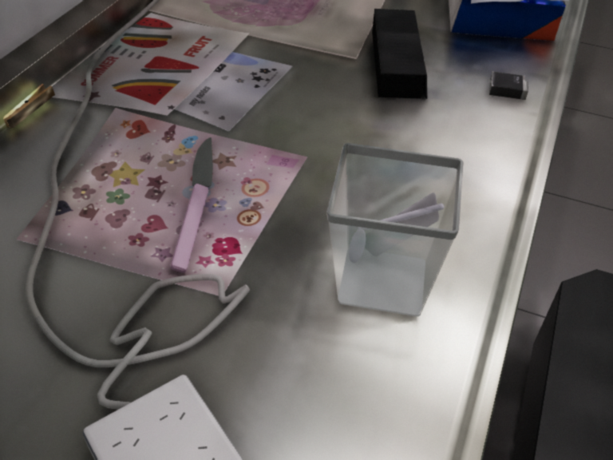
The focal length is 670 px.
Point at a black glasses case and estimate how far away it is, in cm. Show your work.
Pixel: (408, 67)
Opposite edges: (374, 56), (422, 51)
Size in the image = √((422 − 374)² + (56 − 51)²) = 48 px
Actual size ≈ 6.0 cm
Depth = focal length × actual size ÷ size in the image = 670 × 6.0 ÷ 48 = 83.8 cm
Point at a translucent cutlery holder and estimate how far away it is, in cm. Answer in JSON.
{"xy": [409, 258], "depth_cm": 49.6}
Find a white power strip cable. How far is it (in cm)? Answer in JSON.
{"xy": [236, 300], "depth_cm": 54.9}
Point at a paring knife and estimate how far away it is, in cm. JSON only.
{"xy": [205, 175], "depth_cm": 66.6}
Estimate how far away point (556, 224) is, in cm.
179.7
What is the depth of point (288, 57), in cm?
84.2
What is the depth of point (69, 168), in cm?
68.2
